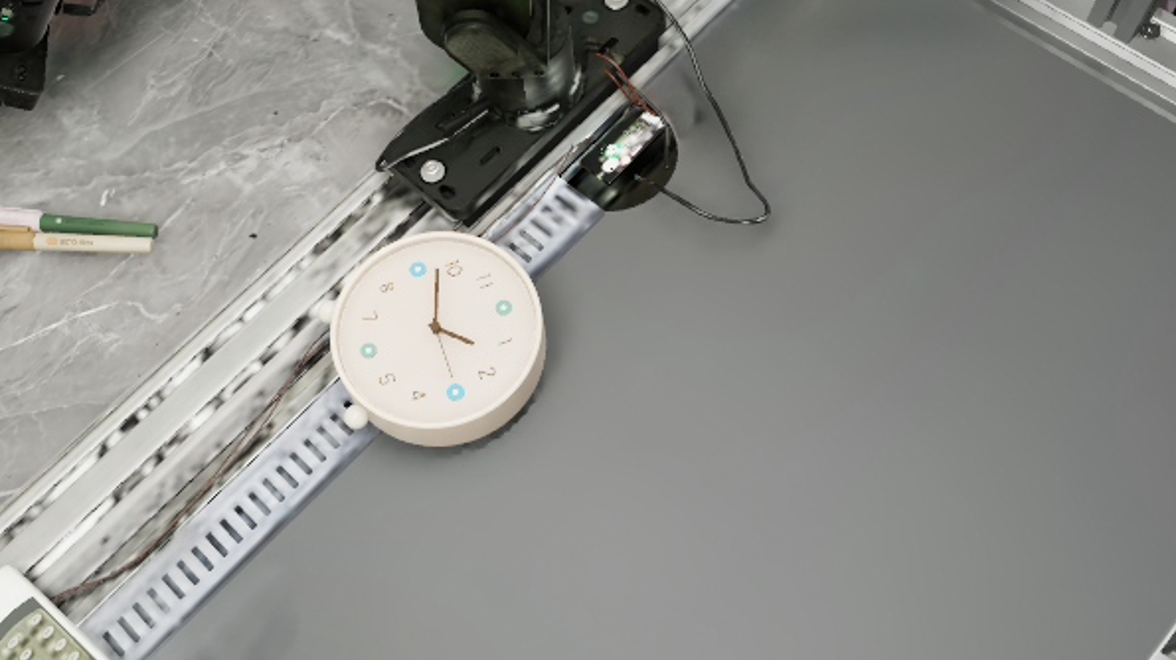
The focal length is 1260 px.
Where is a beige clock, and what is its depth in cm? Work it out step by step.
Position in the image: (455, 342)
Edge pixels: (334, 365), (541, 313)
Size in pixels = sqrt((541 - 334)**2 + (365 - 313)**2) = 213 px
True size ~ 12.2 cm
Depth = focal length * true size / size in pixels = 1260 * 12.2 / 213 = 72.2 cm
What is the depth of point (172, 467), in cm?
74.8
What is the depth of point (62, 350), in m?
0.798
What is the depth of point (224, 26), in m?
0.906
